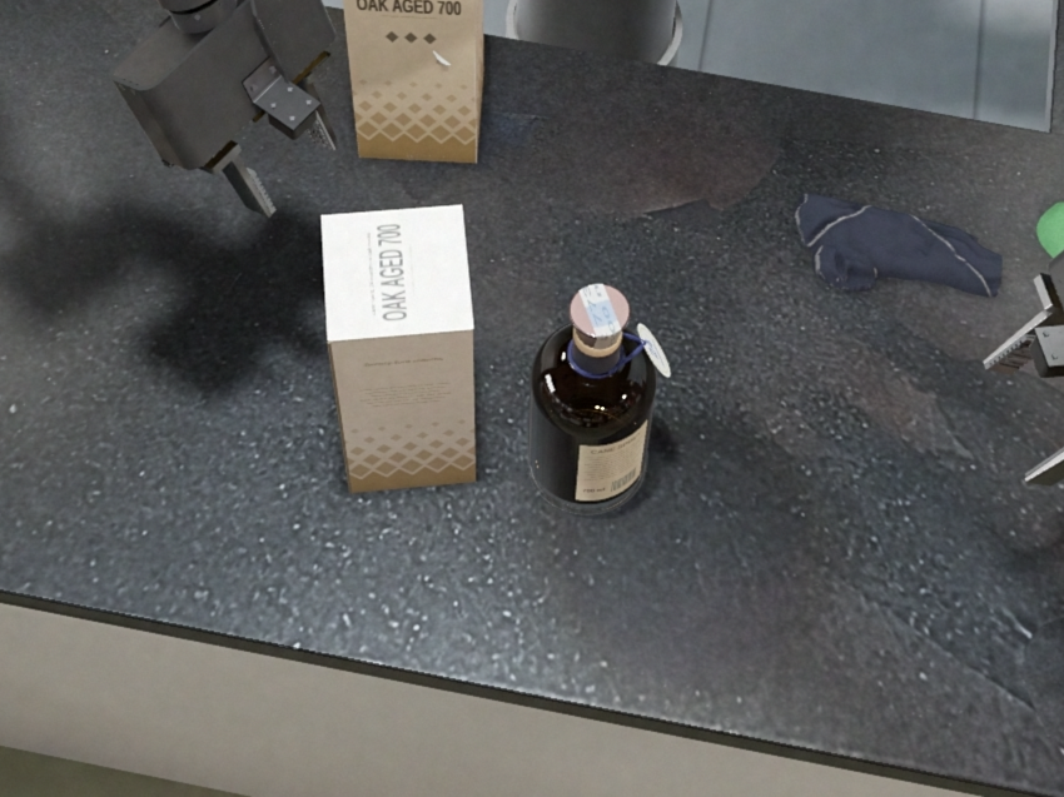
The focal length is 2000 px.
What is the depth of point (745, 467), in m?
1.589
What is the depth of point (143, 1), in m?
1.806
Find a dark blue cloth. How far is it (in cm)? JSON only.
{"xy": [845, 248], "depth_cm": 168.5}
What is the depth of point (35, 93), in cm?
174.5
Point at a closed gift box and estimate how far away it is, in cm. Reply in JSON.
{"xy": [381, 397], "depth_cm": 143.0}
